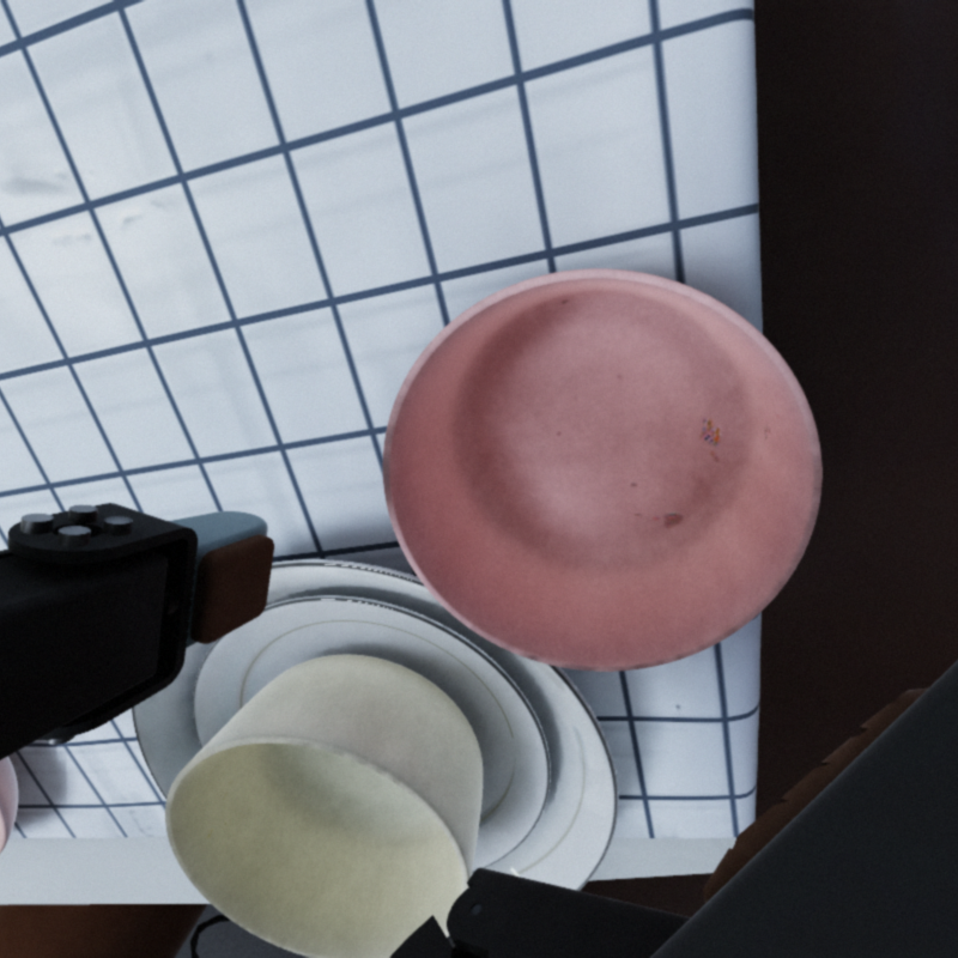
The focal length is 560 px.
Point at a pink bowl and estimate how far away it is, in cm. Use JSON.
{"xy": [588, 479], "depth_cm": 19.6}
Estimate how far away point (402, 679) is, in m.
0.212
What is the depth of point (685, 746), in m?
0.236
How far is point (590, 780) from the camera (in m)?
0.220
